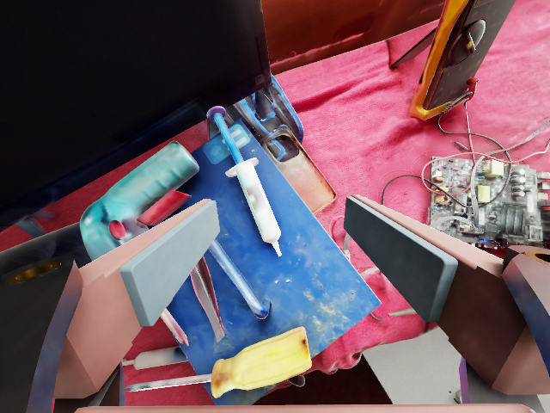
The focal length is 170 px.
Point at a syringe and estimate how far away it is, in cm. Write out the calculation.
Location: (252, 196)
Edges: (209, 110), (280, 234)
Apparent span = sqrt((280 - 209)^2 + (234 - 110)^2) = 143 px
Physical span ≈ 14.5 cm
Distance = focal length * physical span / apparent span = 170 * 14.5 / 143 = 17.2 cm
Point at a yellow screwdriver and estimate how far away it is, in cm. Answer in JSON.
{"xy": [275, 355], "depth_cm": 14.4}
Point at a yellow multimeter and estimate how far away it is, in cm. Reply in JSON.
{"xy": [448, 56], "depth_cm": 24.0}
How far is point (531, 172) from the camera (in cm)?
29.9
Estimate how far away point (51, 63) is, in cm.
15.2
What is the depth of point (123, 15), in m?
0.148
